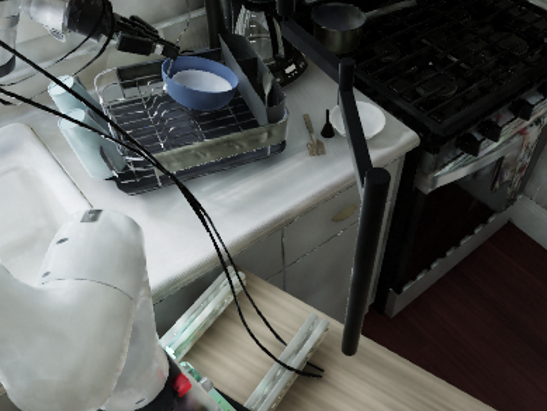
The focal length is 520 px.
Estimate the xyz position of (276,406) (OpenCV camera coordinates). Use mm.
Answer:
(7, 354, 912)

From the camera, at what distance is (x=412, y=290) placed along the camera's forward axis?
1.87 m

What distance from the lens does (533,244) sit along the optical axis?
84.23 inches

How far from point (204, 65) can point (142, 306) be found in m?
0.77

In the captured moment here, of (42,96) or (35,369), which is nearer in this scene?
(35,369)

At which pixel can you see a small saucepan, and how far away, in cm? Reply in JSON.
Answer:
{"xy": [340, 26], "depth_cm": 150.8}

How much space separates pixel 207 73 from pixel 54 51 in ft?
1.16

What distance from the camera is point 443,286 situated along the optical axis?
6.627 ft

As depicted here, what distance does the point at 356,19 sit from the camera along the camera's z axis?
57.70 inches

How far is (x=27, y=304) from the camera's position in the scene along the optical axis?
54.7cm

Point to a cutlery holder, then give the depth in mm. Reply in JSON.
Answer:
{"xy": [231, 44], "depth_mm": 1310}

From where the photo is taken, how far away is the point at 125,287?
0.62 m

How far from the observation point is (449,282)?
6.667 feet

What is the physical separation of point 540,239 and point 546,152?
0.42 metres

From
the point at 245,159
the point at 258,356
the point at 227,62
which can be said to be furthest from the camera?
the point at 227,62

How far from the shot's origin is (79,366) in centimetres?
53.8

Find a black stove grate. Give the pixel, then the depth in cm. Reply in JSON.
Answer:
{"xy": [477, 106], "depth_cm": 128.5}

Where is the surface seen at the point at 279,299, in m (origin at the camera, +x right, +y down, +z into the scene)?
(0.015, 0.192, 1.066)

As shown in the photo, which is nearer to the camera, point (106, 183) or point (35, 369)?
point (35, 369)

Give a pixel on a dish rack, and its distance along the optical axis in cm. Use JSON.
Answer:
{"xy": [193, 151], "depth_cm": 109.4}

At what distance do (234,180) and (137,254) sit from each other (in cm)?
54.6
